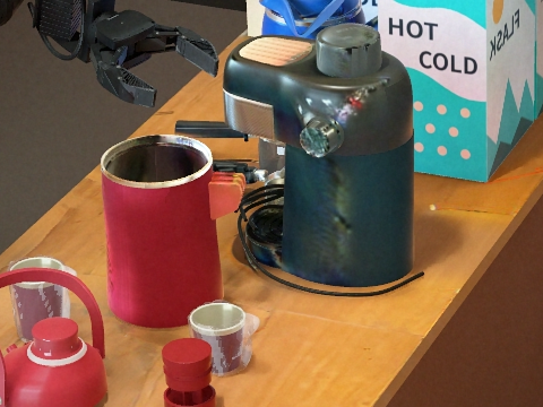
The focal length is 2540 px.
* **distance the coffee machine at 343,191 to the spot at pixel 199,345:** 1 foot
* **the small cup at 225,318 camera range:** 10 feet
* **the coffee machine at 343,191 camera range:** 10 feet
